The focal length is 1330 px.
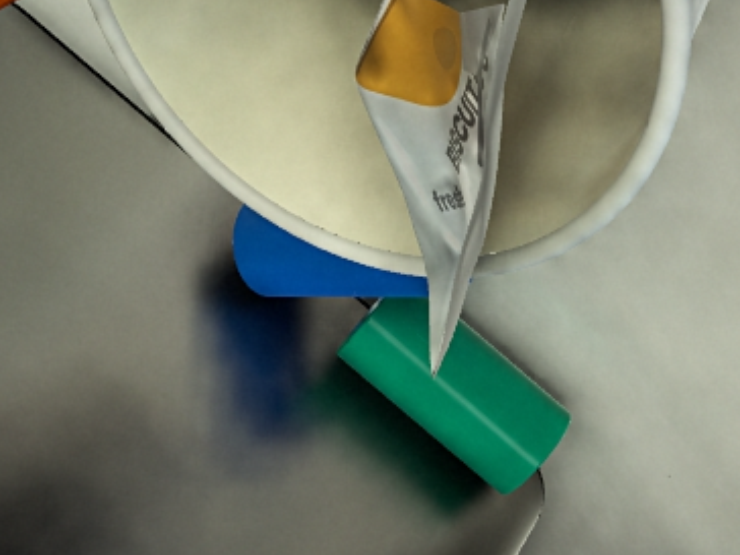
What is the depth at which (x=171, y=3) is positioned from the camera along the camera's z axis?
7.95 inches

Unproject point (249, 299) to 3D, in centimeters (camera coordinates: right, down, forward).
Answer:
(-3.3, 0.6, 36.4)

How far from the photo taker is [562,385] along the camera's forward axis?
1.192ft

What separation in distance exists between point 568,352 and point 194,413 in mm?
100

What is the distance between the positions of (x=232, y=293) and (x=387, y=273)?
2.19 inches

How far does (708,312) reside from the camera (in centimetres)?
32.2

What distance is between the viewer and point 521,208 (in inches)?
7.49

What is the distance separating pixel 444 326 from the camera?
18.1 centimetres

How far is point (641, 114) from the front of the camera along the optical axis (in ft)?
0.589

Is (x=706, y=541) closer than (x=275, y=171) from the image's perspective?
No

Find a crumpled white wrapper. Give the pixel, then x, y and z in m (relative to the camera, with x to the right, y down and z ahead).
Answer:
[403,76], at (0.004, -0.026, 0.172)

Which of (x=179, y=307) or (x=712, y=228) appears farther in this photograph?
(x=179, y=307)

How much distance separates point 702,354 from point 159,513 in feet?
0.459

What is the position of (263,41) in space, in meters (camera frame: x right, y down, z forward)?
(-0.017, -0.037, 0.213)

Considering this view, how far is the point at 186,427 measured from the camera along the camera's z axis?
1.102 ft

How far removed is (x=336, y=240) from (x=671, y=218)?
0.446ft

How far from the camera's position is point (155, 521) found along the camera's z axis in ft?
1.049

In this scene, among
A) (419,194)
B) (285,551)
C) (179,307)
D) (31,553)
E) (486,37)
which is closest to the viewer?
(486,37)
